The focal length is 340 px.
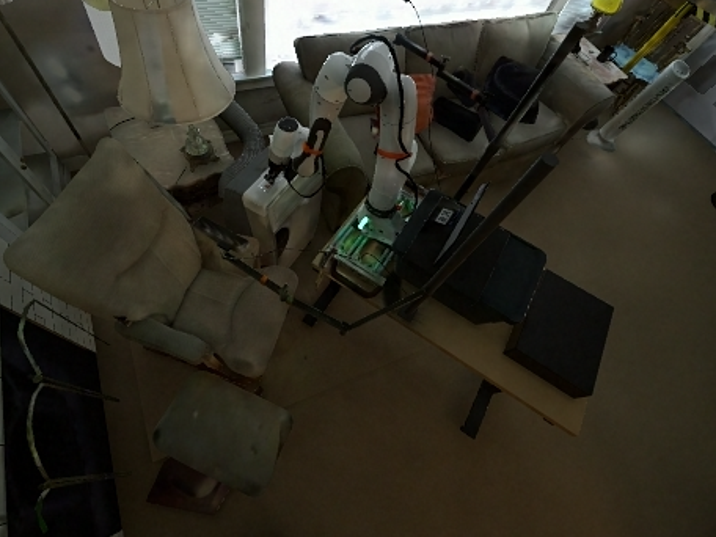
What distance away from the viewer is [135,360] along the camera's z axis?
1.77 metres

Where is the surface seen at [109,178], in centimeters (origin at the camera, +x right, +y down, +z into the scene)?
(-91.4, -32.9, 117.6)

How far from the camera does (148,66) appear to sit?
1.20 meters

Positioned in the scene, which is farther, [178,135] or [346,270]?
[178,135]

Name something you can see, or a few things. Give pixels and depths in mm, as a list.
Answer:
- armchair (187,303): 1580 mm
- footstool (226,445): 1330 mm
- black box (564,360): 1349 mm

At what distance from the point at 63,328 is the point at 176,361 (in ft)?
1.82

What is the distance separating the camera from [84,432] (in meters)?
1.40

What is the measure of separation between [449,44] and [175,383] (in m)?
2.70

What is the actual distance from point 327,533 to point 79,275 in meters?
1.59

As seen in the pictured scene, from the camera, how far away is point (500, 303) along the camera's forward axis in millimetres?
1278

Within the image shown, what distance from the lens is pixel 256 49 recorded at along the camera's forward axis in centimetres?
212.4

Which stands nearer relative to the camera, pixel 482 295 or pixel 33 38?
pixel 482 295

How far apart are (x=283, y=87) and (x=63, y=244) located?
5.011ft

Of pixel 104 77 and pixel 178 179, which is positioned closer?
pixel 178 179

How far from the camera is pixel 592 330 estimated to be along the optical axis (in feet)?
4.71

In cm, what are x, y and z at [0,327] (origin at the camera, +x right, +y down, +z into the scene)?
(-125.0, 20.7, 107.5)

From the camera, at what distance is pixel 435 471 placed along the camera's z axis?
1882 mm

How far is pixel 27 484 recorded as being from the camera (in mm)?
980
